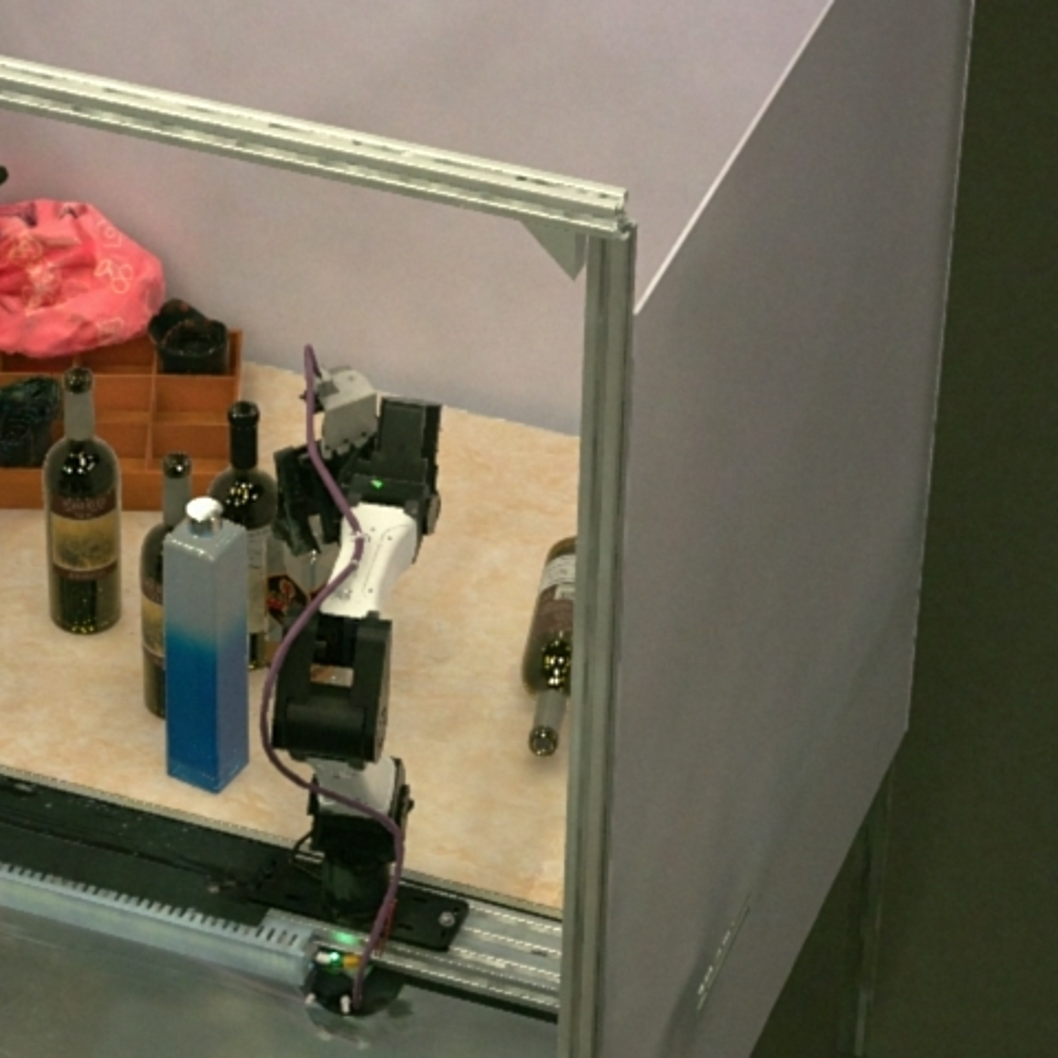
The real width of the dark green wine bottle at [80, 594] is roughly 0.07 m.
The real-world width of the blue square bottle at [199, 569] is close to 0.08 m.
The picture puts the blue square bottle at [199, 569] at a depth of 4.31 m.
Looking through the camera, the dark green wine bottle at [80, 594] is about 4.61 m away.
